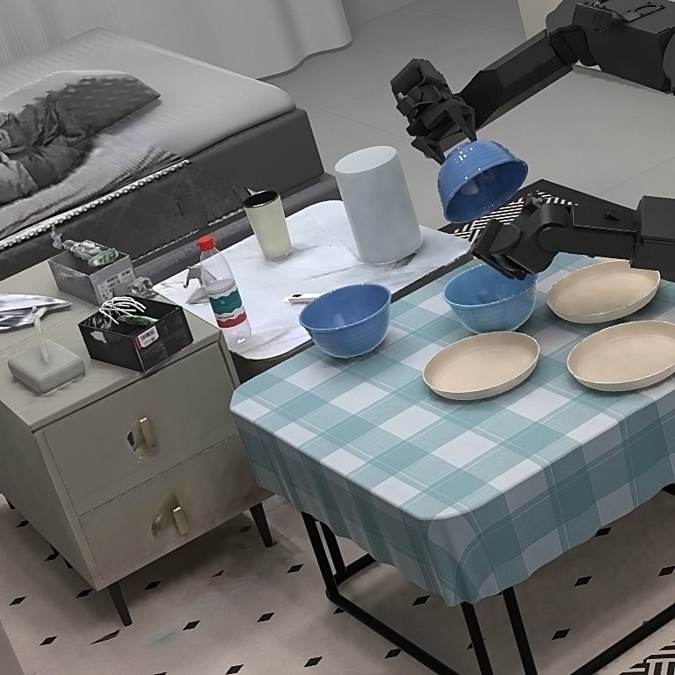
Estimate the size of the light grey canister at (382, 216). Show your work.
Physical size ≈ 24.3 cm
Endpoints: (362, 149), (395, 260)
Apparent size = √((395 − 362)² + (260 − 149)²) = 116 px
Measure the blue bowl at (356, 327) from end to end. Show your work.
Physical size ≈ 16.4 cm
Endpoints: (298, 320), (390, 320)
Apparent size = 390 − 298 = 92 px
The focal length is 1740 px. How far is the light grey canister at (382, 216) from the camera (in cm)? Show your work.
Depth = focal length × physical size / apparent size = 1740 × 24.3 / 116 = 364.5 cm
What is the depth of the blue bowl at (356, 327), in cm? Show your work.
Depth = focal length × physical size / apparent size = 1740 × 16.4 / 92 = 310.2 cm
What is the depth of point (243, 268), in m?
3.871
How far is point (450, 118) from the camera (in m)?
3.140
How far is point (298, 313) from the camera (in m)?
3.576
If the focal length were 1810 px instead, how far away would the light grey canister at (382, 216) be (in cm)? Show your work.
Depth = focal length × physical size / apparent size = 1810 × 24.3 / 116 = 379.2 cm
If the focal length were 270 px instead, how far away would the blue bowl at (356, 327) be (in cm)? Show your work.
Depth = focal length × physical size / apparent size = 270 × 16.4 / 92 = 48.1 cm
